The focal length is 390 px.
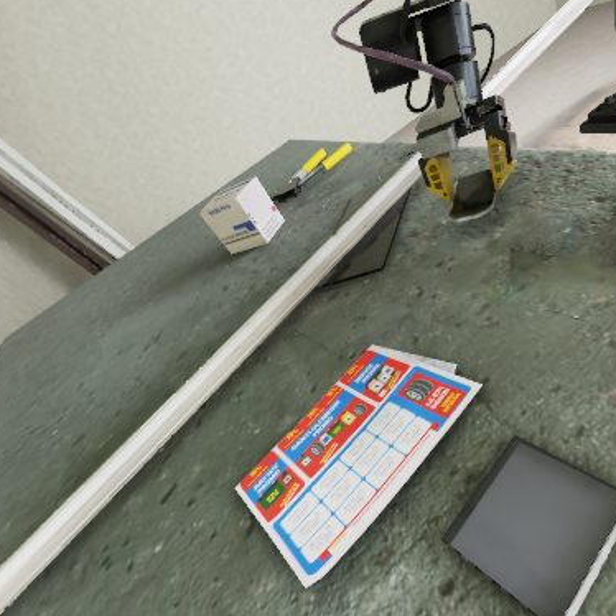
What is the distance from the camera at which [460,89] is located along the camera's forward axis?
15.97 inches

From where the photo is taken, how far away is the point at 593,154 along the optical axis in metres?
0.490

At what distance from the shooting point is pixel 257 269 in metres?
0.817

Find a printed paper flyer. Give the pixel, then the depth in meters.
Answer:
[320, 463], 0.349 meters

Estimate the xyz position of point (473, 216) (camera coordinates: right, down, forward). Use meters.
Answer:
(0.216, -0.110, 0.478)

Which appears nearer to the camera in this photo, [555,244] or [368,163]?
[555,244]

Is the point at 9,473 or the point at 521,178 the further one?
the point at 9,473

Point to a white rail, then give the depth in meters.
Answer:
[5,590], 0.453 meters

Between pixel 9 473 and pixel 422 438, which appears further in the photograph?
pixel 9 473

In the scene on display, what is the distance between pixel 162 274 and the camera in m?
1.154

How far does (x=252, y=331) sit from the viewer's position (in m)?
0.579

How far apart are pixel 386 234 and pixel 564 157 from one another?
0.269 meters

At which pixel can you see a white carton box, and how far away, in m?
(234, 211), 0.874 m

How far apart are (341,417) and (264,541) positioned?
130 millimetres

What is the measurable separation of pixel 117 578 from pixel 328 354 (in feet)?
1.020

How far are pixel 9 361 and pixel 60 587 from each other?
41.38 inches

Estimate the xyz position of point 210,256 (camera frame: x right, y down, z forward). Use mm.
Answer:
(-211, -112, 1051)

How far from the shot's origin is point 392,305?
484 mm

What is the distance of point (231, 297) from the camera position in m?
0.782

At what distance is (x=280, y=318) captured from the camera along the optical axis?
581mm

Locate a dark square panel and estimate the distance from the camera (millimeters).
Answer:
[546, 508], 214 millimeters
